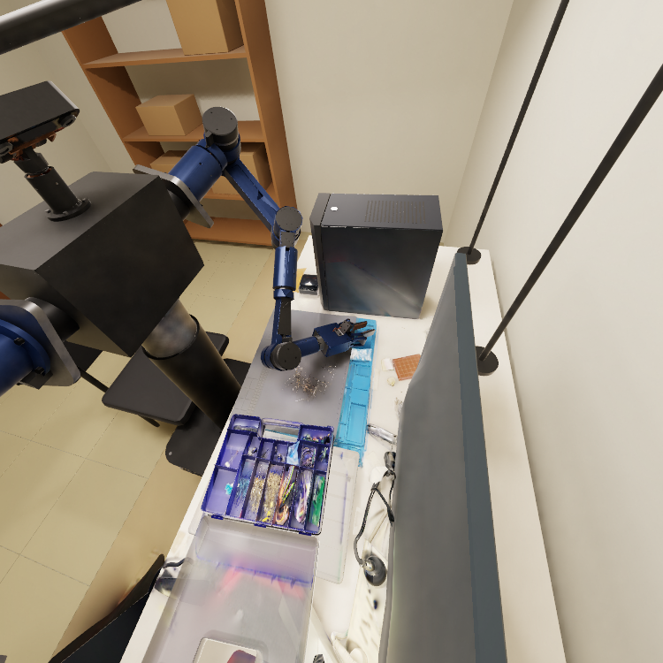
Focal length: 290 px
Given the surface at (x=387, y=289) and the black computer case at (x=385, y=249), return the one farther from the camera. -> The surface at (x=387, y=289)
From this vantage point, how far off is the translucent plastic container at (x=229, y=561)? No need to be exact. -> 62 cm
The black computer case at (x=385, y=249) from the surface at (x=368, y=615), distance? No need to be exact. -> 76 cm
Estimate depth: the surface at (x=221, y=474). No need to be exact. -> 68 cm
